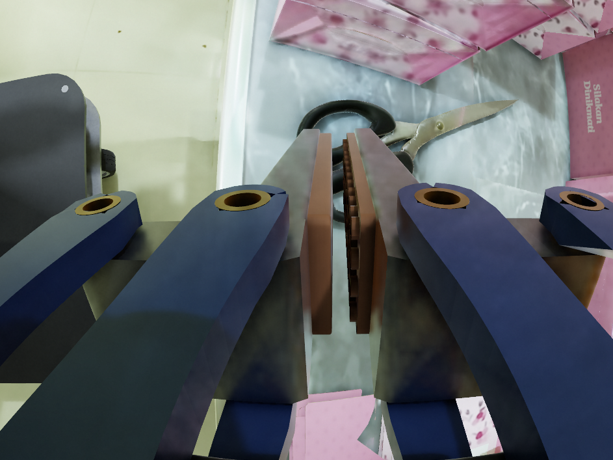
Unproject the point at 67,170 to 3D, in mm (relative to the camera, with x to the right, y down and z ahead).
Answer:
(-356, -88, 493)

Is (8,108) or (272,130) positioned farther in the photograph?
(8,108)

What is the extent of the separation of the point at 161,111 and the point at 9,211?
0.505 metres

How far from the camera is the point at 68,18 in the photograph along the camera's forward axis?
80.6 cm

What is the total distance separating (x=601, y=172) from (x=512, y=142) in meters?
0.096

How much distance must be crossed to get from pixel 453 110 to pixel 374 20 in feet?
0.354

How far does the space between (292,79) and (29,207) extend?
0.474 metres

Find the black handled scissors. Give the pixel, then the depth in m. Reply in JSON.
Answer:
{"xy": [445, 120], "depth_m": 0.266}

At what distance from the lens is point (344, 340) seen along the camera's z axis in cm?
25.2

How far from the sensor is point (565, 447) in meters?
0.012

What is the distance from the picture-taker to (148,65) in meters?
0.873

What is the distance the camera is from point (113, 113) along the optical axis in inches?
33.52

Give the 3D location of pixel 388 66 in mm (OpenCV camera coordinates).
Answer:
(57, -114, 249)

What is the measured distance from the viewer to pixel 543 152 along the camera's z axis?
1.001ft

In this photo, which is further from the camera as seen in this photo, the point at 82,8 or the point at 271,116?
the point at 82,8

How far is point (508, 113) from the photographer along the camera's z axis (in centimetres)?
29.3

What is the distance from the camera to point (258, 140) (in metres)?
0.237

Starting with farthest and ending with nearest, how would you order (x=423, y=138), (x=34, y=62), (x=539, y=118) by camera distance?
(x=34, y=62), (x=539, y=118), (x=423, y=138)
